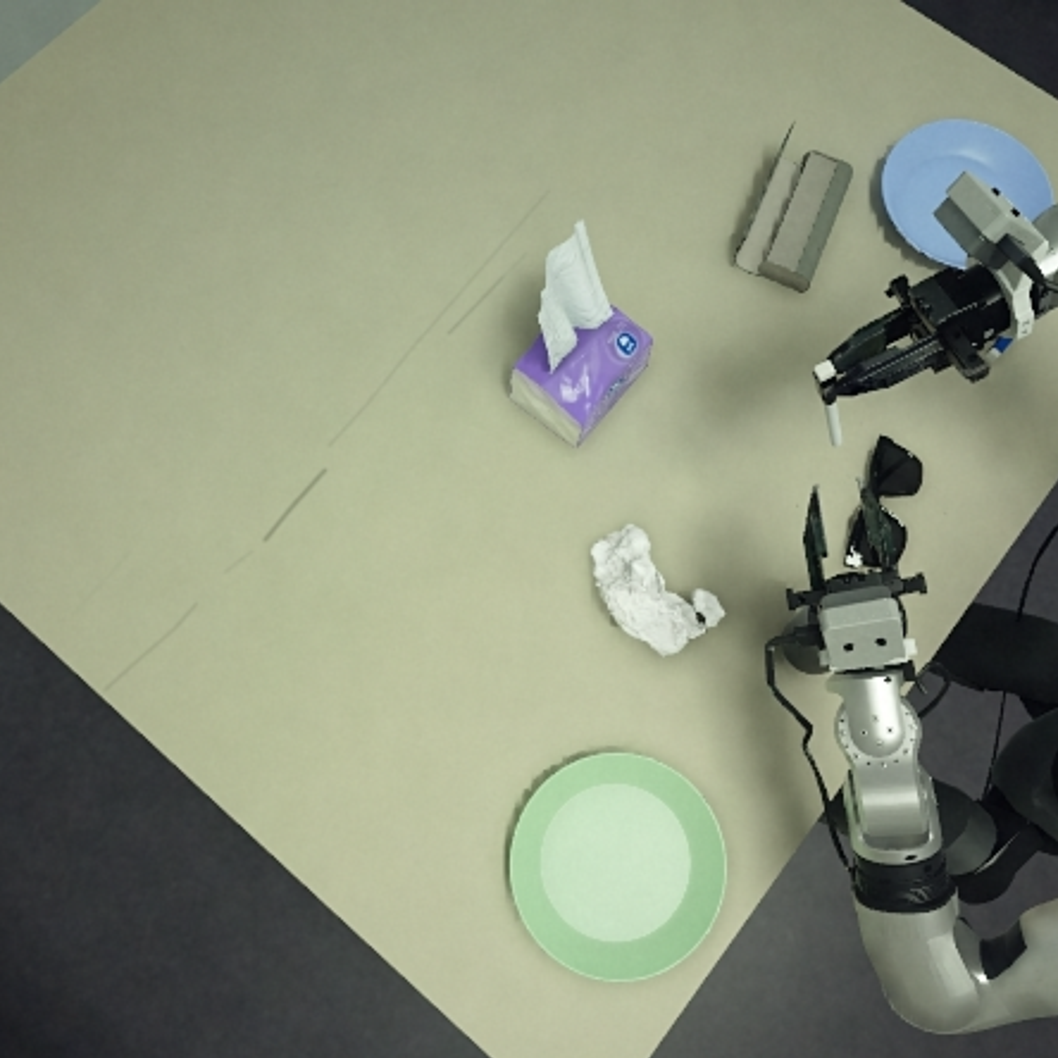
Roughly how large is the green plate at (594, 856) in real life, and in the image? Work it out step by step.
Real size ≈ 18.8 cm
Edges: (618, 752), (618, 981)
Size in pixels = 981 - 752 = 229 px
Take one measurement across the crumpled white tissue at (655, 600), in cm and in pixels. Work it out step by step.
Real size ≈ 12.7 cm
Edges: (595, 546), (695, 636)
Size in pixels = √((695 - 595)² + (636 - 546)²) = 135 px
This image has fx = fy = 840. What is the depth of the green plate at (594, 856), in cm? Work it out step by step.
Distance from the camera = focal length · real size / size in pixels = 840 · 18.8 / 229 = 69.0 cm
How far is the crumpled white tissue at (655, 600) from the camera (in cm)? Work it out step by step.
Distance from the camera = focal length · real size / size in pixels = 840 · 12.7 / 135 = 79.0 cm
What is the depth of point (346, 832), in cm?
75.0
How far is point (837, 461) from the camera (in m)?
0.856
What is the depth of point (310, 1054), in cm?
140.1
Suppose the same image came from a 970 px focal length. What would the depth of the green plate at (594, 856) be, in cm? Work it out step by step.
Distance from the camera = focal length · real size / size in pixels = 970 · 18.8 / 229 = 79.6 cm
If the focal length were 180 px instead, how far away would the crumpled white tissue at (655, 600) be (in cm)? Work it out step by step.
Distance from the camera = focal length · real size / size in pixels = 180 · 12.7 / 135 = 16.9 cm
